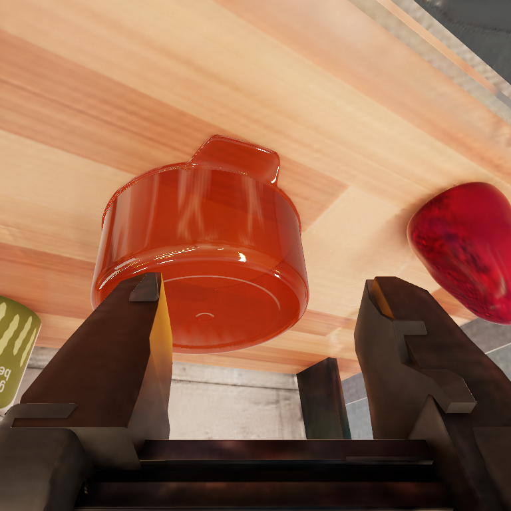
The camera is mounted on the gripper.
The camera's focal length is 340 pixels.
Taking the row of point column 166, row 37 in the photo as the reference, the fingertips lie below it.
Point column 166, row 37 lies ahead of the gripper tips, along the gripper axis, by 0.03 m.
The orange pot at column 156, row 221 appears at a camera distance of 0.10 m.
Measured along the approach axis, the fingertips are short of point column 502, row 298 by 0.02 m.
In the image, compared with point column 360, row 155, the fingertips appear lower.
